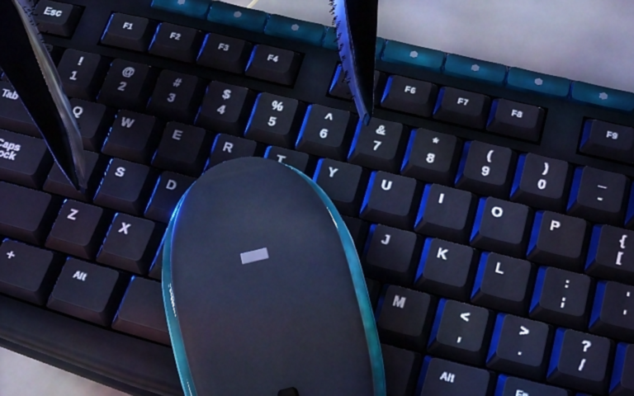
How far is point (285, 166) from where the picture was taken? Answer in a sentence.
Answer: The camera sees point (285, 166) at a depth of 292mm.
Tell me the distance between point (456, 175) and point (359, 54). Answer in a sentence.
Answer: The vector from point (456, 175) to point (359, 54) has a length of 68mm.
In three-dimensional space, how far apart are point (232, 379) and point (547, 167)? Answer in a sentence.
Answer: The actual distance between point (232, 379) and point (547, 167) is close to 131mm.
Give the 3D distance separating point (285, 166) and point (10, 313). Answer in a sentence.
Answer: Measured point to point, point (285, 166) and point (10, 313) are 105mm apart.
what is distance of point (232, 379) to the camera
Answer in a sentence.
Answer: Point (232, 379) lies at roughly 260mm from the camera.
